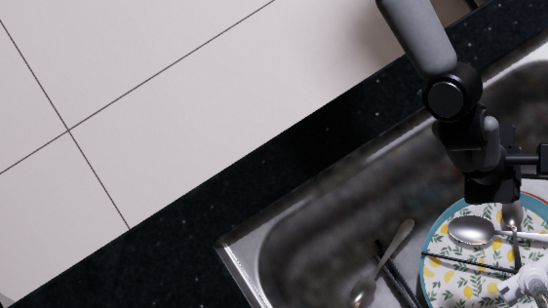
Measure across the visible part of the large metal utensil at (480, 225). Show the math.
Real span ≈ 4.1 cm
Edges: (480, 215), (480, 244)
Span in the image = 244 - 215 = 29 px
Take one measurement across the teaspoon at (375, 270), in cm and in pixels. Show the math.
Real span ≈ 14.8 cm
Edges: (352, 306), (411, 218)
Span in the image = √((411 - 352)² + (306 - 218)²) = 106 px
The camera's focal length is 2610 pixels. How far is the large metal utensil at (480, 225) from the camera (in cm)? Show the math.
Distance from the camera = focal length · real span / span in the image = 2610 · 4.1 / 29 = 369.0 cm
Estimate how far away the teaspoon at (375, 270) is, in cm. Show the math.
Distance from the camera = focal length · real span / span in the image = 2610 · 14.8 / 106 = 364.4 cm
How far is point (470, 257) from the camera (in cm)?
363.5
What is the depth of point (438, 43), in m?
3.205
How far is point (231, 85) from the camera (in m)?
4.382
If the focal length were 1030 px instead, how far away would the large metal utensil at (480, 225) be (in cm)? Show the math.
Distance from the camera = focal length · real span / span in the image = 1030 · 4.1 / 29 = 145.6 cm
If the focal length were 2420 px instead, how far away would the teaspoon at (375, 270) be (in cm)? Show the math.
Distance from the camera = focal length · real span / span in the image = 2420 · 14.8 / 106 = 337.9 cm
